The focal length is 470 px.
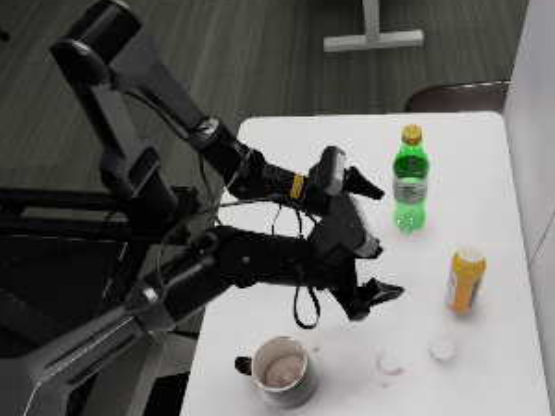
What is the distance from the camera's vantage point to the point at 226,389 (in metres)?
0.78

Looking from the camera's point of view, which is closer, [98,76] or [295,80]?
[98,76]

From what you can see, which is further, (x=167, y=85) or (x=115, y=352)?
(x=167, y=85)

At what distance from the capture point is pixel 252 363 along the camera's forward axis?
2.273 feet

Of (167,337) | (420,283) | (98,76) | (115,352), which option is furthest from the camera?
(167,337)

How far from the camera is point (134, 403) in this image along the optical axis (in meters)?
1.29

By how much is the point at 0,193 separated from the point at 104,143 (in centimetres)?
48.8

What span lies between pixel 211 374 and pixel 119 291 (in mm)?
275

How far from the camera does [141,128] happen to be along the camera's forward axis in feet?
7.85

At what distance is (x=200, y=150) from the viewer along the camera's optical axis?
0.69 metres

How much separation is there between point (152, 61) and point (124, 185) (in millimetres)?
269

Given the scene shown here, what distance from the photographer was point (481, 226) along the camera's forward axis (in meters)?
0.84

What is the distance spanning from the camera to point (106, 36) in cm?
60.6

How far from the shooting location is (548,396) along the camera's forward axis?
65.5 centimetres

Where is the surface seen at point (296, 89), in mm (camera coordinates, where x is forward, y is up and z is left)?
(2334, 568, -111)

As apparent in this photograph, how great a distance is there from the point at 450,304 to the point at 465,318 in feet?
0.13

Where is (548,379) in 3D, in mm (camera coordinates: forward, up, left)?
(656, -265, -418)
